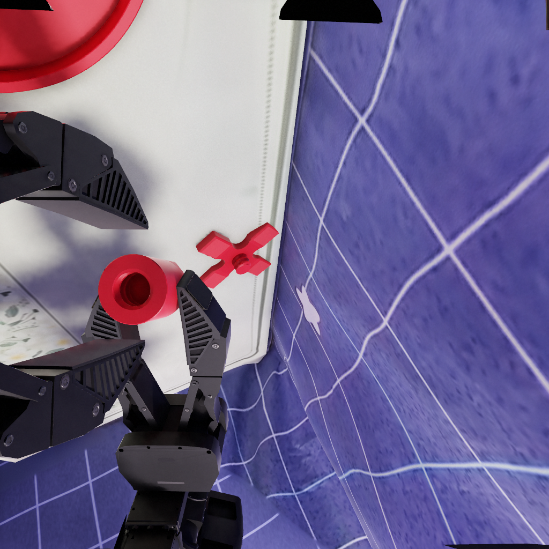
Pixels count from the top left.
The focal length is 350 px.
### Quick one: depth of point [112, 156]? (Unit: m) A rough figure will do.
I'd say 0.16 m.

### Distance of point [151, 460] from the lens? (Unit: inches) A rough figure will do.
Maybe 11 in.

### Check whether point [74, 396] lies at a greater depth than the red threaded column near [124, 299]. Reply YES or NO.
NO.

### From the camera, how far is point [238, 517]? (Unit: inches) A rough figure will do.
Approximately 15 in.

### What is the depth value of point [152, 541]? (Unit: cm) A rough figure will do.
The camera is 27 cm from point [152, 541].

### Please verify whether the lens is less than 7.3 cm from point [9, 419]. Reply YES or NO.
NO.

